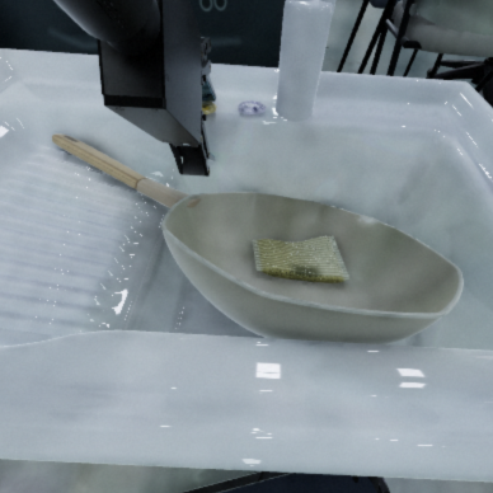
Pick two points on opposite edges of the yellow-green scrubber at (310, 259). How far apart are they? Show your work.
Actual span ≈ 13.0 cm
Endpoints: (255, 263), (341, 258)
Apparent span = √((341 - 255)² + (263 - 258)²) = 86 px
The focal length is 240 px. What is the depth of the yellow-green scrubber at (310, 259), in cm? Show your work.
Depth = focal length × actual span / apparent span = 240 × 13.0 / 86 = 36.3 cm
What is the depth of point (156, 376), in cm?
14.9
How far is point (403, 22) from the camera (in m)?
0.861
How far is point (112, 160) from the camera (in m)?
0.335
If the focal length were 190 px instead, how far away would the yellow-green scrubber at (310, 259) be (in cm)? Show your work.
Depth = focal length × actual span / apparent span = 190 × 13.0 / 86 = 28.7 cm
